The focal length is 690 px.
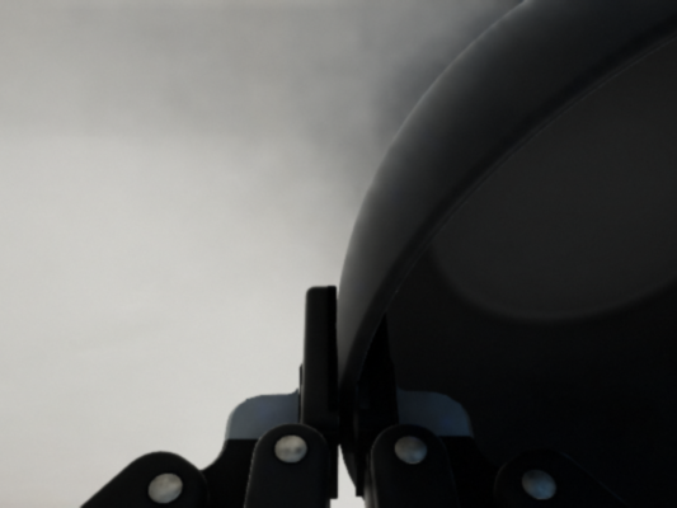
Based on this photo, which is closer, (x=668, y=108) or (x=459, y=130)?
(x=459, y=130)

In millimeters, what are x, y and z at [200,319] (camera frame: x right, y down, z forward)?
(-42, 20, 208)

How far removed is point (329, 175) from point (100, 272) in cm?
7.0

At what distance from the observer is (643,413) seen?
0.708ft

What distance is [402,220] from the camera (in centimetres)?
10.7

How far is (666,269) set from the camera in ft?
0.706

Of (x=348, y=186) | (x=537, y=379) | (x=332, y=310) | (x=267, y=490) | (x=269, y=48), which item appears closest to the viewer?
(x=267, y=490)

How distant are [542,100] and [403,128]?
1.68 inches

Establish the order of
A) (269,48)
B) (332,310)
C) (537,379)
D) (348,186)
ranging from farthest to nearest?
(537,379), (348,186), (269,48), (332,310)

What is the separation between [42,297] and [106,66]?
0.074m

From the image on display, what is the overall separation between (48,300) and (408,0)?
0.127 m

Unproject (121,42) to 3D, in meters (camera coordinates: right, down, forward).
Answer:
(-0.049, -0.047, 0.154)

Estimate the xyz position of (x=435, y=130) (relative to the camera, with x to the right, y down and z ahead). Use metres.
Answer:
(0.016, -0.020, 0.112)

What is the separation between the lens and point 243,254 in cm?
19.6

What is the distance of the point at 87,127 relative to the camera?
0.542 feet

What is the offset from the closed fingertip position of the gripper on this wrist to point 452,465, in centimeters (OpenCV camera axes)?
(1.7, 2.0, -3.9)

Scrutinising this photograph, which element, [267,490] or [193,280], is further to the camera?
[193,280]

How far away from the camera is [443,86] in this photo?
0.122m

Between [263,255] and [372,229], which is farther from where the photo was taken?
[263,255]

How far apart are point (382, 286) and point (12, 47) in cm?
10.3

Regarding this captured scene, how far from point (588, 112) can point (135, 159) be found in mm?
115

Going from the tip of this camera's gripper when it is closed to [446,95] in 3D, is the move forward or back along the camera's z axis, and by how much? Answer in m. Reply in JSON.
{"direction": "back", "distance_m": 0.032}

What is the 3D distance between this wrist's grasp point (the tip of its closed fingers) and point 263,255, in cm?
5.5

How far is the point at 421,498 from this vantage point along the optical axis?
3.91 inches

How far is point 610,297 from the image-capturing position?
0.219 meters

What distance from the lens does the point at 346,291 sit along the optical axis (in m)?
0.126

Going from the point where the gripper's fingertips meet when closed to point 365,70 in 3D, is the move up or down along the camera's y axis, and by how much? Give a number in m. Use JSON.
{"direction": "up", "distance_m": 0.058}
